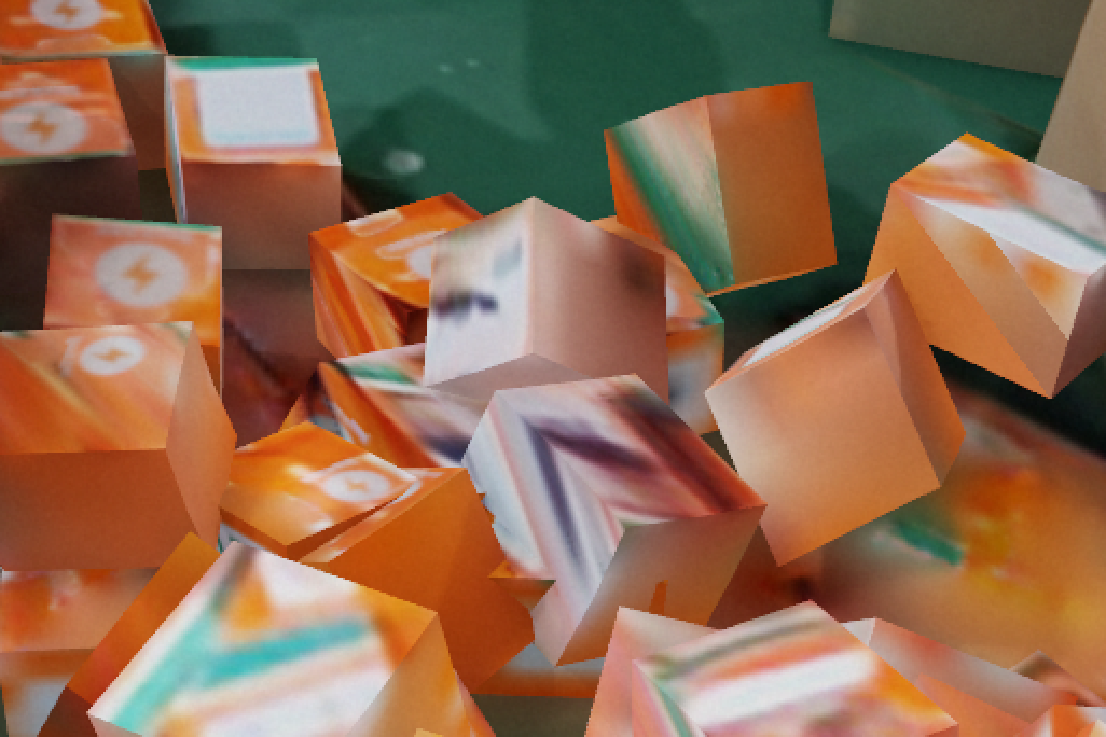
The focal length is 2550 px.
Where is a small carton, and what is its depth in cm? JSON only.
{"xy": [37, 481], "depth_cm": 57.4}
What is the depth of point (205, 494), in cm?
59.1
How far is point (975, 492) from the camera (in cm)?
70.5
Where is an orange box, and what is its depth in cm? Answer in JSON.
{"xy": [70, 9], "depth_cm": 75.1}
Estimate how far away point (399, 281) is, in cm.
68.7
